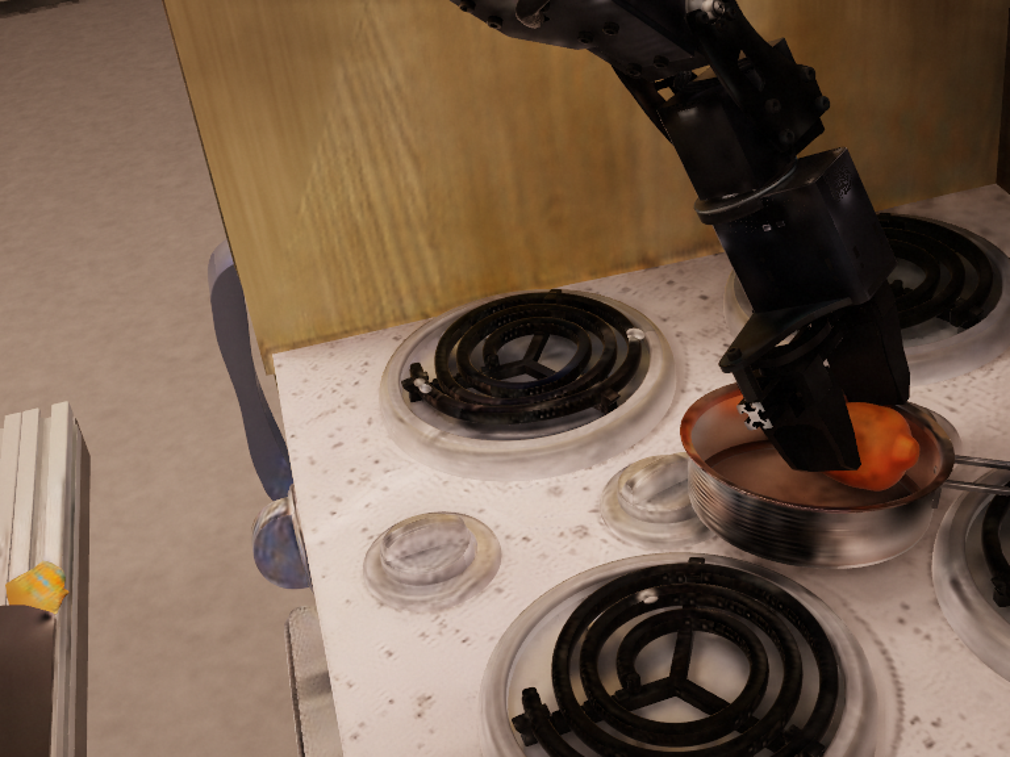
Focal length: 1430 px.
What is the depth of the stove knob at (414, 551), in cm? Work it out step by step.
Actual size: about 3.5 cm
Endpoints: (380, 558), (471, 540)
Size in the image = sqrt((471 - 380)^2 + (558 - 540)^2) = 93 px
Distance = focal length * actual size / size in the image = 1430 * 3.5 / 93 = 53.8 cm
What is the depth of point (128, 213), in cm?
222.8
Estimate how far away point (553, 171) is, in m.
0.678
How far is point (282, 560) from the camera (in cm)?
66.3
